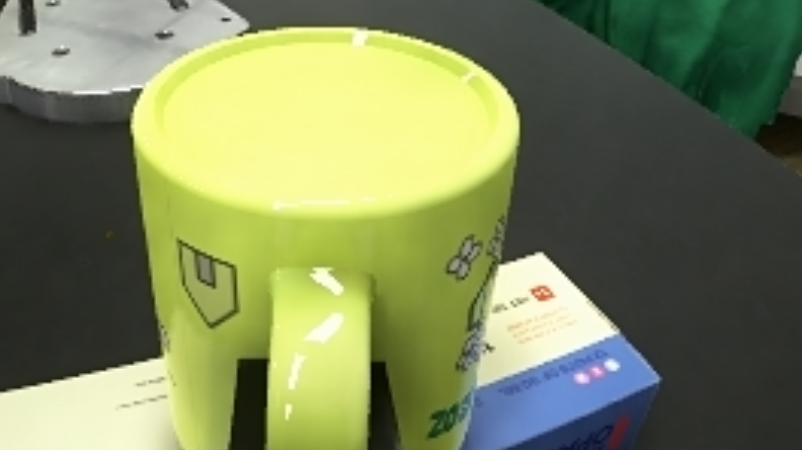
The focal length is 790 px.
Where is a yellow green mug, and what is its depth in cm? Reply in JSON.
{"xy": [396, 208], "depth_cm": 13.6}
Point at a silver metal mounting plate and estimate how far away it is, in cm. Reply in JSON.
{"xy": [71, 50], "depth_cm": 50.0}
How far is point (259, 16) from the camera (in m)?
0.60
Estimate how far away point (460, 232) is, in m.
0.15
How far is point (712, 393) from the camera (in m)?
0.27
